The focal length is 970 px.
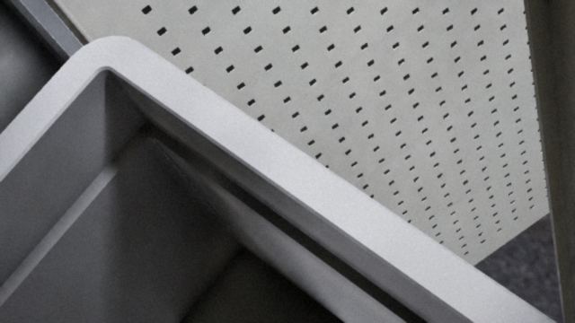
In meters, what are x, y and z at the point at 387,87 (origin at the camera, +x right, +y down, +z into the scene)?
(0.131, -0.097, 1.264)

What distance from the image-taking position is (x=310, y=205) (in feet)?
1.021

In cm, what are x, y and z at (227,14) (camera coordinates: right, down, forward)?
(-6.2, -15.3, 100.6)

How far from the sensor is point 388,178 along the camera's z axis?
1.446 metres

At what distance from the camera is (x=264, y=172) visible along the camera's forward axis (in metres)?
0.321

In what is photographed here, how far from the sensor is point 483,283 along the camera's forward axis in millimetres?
286

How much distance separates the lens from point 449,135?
1.449 meters

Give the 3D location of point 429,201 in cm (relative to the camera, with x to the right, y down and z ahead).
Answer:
(23.2, 6.5, 157.7)

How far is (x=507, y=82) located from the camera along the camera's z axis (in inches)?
55.99

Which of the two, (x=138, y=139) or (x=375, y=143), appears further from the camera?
(x=375, y=143)

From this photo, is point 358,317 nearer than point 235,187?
No

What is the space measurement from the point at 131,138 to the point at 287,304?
0.453 feet

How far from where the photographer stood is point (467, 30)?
1.266 m

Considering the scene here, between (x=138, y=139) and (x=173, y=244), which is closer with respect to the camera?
(x=138, y=139)

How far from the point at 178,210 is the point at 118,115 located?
0.246 ft

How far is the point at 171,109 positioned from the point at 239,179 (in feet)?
0.124

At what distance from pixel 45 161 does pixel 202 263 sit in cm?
14.0

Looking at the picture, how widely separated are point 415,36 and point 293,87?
177 mm

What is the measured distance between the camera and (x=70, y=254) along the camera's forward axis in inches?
15.54

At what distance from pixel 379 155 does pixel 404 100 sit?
10.9 centimetres

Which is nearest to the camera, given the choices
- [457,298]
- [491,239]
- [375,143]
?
[457,298]

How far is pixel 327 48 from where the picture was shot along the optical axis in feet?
3.732

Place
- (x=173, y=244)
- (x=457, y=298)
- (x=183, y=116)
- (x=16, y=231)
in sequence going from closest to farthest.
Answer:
(x=457, y=298) → (x=183, y=116) → (x=16, y=231) → (x=173, y=244)
